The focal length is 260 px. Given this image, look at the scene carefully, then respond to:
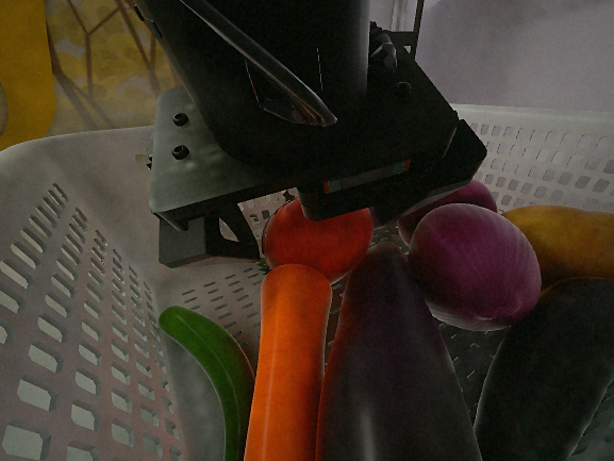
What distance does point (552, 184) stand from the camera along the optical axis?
20.9 cm

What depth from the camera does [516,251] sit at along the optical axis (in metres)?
0.123

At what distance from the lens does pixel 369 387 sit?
0.074 metres

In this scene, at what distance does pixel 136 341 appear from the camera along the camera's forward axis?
112 millimetres

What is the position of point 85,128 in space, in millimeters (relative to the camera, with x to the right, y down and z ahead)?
(-140, -64, 173)

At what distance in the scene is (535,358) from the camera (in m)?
0.105

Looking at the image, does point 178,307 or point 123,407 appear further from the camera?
point 178,307

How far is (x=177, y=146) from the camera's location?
0.307 feet

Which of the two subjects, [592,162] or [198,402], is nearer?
[198,402]

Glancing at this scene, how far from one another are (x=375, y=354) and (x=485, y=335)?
0.356ft

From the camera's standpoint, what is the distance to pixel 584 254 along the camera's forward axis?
14.5cm

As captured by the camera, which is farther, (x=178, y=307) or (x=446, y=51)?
(x=446, y=51)

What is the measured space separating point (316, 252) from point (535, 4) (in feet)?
1.270

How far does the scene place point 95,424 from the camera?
0.067 m

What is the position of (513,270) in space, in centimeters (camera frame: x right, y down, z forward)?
(9.5, 1.9, 11.8)

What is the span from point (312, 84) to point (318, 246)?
0.304 ft

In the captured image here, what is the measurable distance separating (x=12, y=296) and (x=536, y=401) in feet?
0.543
